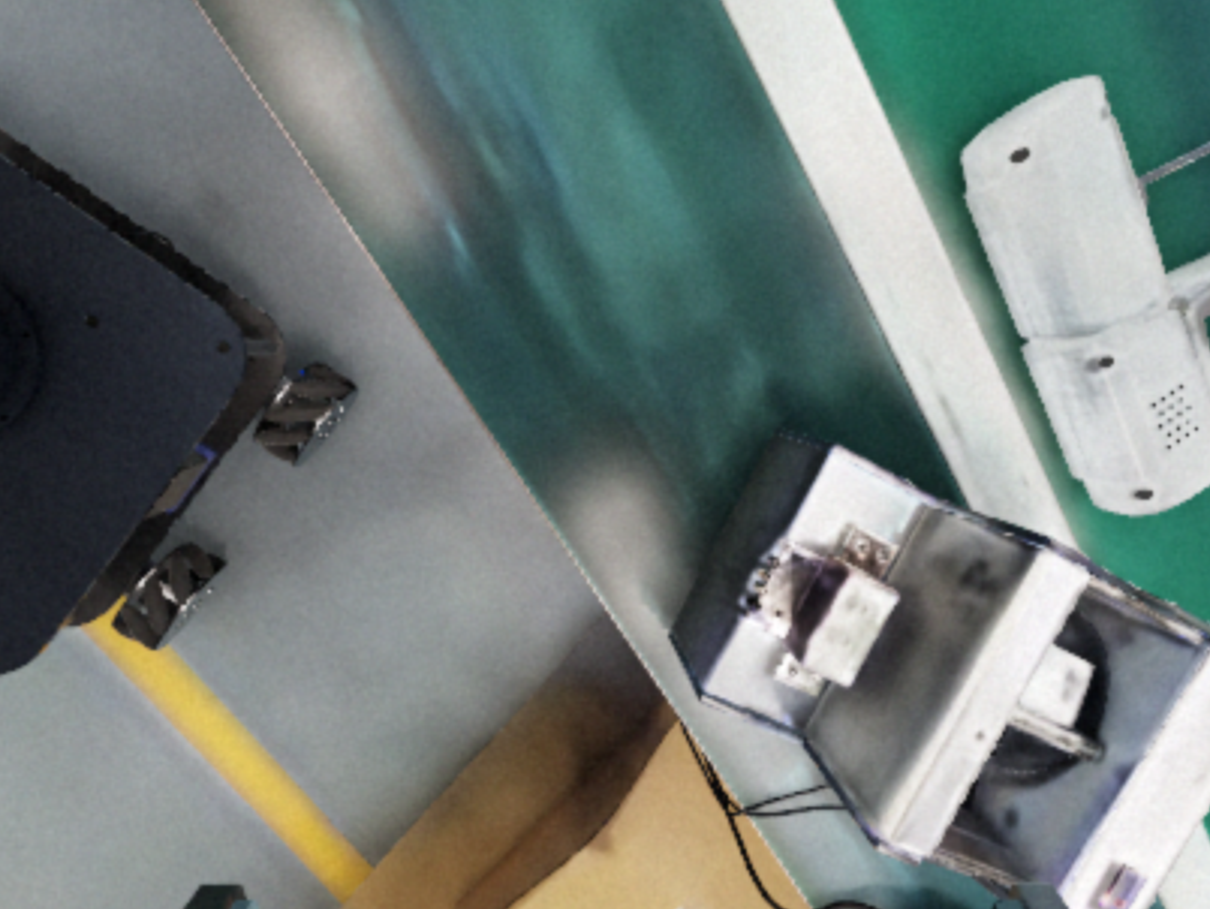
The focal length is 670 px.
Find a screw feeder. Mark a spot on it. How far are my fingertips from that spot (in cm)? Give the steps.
Where the fingertips would meet: pixel (630, 850), depth: about 9.7 cm
Screw feeder: pixel (1100, 723), depth: about 26.8 cm
Forward = object depth - fingertip depth = 26.8 - 9.7 = 17.1 cm
Right of the fingertips: about 18.4 cm
Down from the fingertips: about 4.8 cm
Straight-line distance = sqrt(forward^2 + right^2 + down^2) = sqrt(17.1^2 + 18.4^2 + 4.8^2) = 25.6 cm
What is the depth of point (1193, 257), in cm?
39.0
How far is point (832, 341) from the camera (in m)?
0.355
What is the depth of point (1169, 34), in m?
0.363
